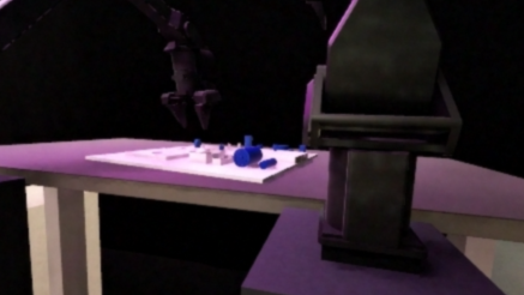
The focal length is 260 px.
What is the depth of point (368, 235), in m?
0.157
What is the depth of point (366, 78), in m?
0.168
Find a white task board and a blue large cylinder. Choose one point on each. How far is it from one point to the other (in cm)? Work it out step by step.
White task board: at (174, 157), depth ≈ 51.3 cm
Blue large cylinder: at (246, 158), depth ≈ 44.8 cm
Offset in the image plane ≈ 15.0 cm
Depth offset = 51.3 - 44.8 = 6.5 cm
Straight-line distance = √(offset in the image plane² + depth offset²) = √(15.0² + 6.5²) = 16.3 cm
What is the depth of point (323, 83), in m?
0.185
